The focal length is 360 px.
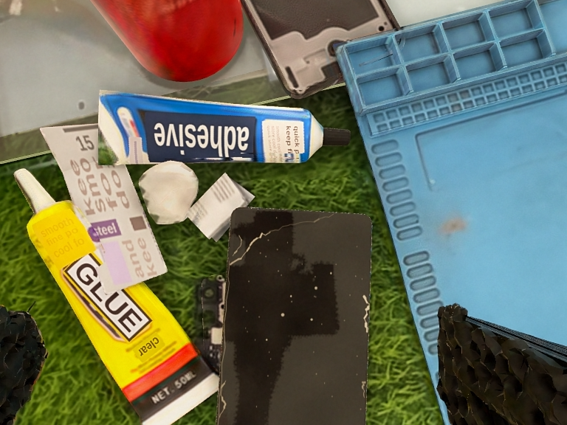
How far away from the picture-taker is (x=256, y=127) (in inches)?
7.44

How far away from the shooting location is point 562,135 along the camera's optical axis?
204 mm

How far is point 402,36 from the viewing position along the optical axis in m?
0.198

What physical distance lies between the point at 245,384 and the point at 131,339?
2.44 inches

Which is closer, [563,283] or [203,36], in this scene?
[203,36]

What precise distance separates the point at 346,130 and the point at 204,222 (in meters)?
0.092

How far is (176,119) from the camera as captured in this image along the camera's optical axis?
0.630ft

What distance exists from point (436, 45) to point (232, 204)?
144mm

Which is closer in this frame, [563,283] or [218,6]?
[218,6]

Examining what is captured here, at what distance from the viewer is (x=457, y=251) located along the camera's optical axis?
0.199 m

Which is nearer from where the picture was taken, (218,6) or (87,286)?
(218,6)

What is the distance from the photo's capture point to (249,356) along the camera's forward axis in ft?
0.592

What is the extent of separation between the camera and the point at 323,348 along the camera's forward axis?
182 millimetres

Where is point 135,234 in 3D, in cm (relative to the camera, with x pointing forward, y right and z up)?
(19.0, -7.8, -1.1)

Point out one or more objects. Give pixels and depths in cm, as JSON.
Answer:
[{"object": "crumpled tissue", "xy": [163, 186], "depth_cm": 18.8}, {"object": "black phone", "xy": [285, 291], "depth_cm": 18.4}, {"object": "yellow glue tube", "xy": [123, 338], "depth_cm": 18.3}, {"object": "small paper packet", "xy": [221, 204], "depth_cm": 19.8}]

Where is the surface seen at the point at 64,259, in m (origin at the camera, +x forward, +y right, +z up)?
(0.181, -0.110, -0.023)

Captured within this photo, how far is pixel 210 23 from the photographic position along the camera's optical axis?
165 mm

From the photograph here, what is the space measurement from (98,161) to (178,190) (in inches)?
1.95
